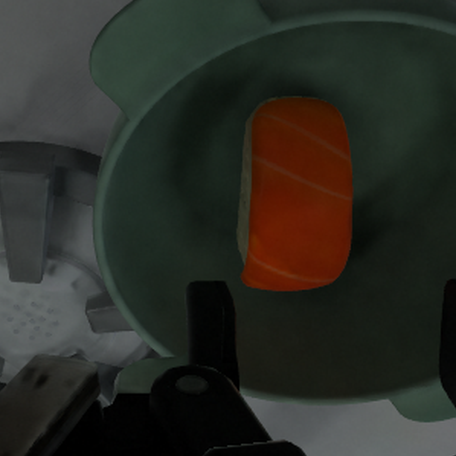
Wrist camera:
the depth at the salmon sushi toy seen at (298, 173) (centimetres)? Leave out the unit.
22.4

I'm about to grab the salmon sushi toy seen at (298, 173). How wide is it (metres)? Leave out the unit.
0.031

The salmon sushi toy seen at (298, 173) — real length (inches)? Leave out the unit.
2.2

